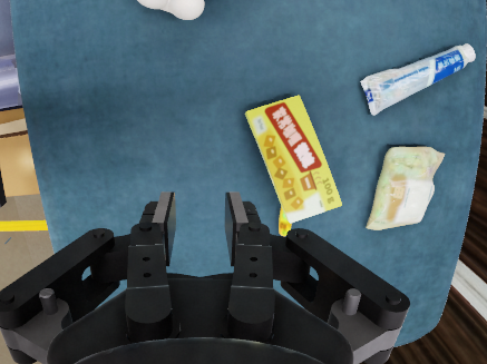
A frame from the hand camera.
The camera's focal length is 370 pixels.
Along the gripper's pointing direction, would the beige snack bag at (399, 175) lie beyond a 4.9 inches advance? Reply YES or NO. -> YES
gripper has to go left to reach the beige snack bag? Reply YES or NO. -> NO
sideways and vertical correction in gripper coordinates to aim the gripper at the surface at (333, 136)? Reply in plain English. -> Move the gripper 7.2 inches to the right and 1.3 inches down.
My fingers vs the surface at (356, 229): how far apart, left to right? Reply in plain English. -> 9.5 inches to the right, roughly.
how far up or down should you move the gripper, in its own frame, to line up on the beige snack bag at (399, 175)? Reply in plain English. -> Go 3.1 inches down.
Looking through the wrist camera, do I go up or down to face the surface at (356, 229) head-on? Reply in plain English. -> Down from the camera's view.
